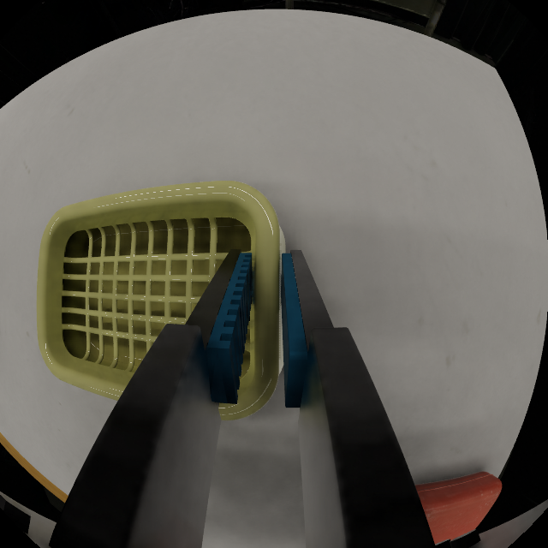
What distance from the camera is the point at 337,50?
129 millimetres

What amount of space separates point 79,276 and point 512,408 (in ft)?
0.92

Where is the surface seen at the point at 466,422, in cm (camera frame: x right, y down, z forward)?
(11.8, 9.1, 10.0)

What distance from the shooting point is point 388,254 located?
11.4 cm

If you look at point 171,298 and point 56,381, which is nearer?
point 171,298

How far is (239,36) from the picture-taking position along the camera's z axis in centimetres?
13.7

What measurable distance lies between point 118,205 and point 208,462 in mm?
95

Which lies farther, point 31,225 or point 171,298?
point 31,225

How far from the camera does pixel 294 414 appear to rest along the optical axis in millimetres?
110

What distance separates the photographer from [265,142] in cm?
12.4

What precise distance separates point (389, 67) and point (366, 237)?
0.14 m

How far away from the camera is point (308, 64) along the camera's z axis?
128mm

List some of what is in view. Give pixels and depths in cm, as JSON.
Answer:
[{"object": "light green soap dish", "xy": [264, 260], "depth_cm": 7.8}]

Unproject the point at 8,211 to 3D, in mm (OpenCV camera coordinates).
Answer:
(-272, -64, 142)

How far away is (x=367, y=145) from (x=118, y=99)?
0.19m

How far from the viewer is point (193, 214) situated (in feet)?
0.30

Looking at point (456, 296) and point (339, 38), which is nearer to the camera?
point (456, 296)

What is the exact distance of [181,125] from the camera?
0.13 m
